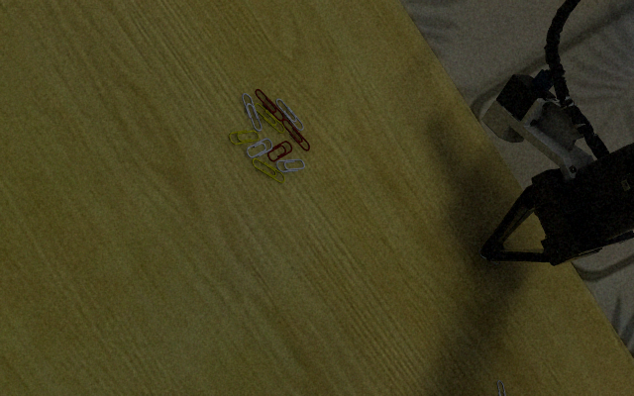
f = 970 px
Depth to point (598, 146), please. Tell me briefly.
About 0.713 m.
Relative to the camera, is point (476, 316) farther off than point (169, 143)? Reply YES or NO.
YES
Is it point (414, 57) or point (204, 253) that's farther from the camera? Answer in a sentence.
Point (414, 57) is the farther one.
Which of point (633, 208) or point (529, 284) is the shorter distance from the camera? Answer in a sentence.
That's point (633, 208).
